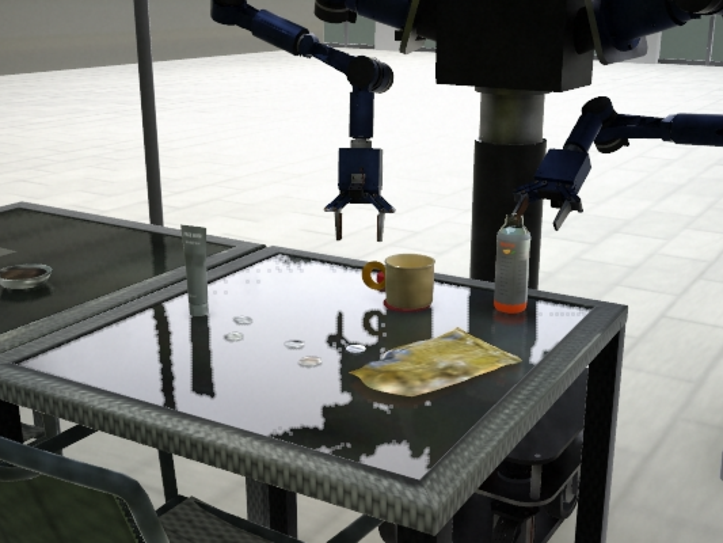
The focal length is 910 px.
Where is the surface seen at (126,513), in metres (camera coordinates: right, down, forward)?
(-0.222, 0.229, 0.868)

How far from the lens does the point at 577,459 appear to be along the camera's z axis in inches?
79.87

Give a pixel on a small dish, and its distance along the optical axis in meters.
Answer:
[37, 278], 1.757 meters

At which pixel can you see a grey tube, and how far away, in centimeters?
(197, 266), 158.6 centimeters

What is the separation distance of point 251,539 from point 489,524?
2.978 feet

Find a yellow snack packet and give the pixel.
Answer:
[395, 368]

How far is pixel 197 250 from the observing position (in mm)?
1582

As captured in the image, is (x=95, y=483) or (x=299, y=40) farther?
(x=299, y=40)

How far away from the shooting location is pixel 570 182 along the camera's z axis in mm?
1694

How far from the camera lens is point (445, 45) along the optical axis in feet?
6.325

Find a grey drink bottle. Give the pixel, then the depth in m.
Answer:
(518,250), 1.580 m

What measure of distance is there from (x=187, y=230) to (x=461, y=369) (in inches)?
21.69

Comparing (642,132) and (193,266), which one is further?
(642,132)

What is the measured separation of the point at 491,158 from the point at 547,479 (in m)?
0.703

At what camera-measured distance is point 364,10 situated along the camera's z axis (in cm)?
201.8

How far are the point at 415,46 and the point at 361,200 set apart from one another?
479mm

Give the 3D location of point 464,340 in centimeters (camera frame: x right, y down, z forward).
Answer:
(16.8, 11.2, 148.0)

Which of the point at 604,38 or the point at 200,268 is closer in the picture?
the point at 200,268

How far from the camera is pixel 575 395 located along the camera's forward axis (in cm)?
212.2

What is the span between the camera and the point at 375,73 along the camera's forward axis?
5.722 ft

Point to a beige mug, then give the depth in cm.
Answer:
[407, 269], 160.5 cm

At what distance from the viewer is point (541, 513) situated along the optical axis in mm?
2297
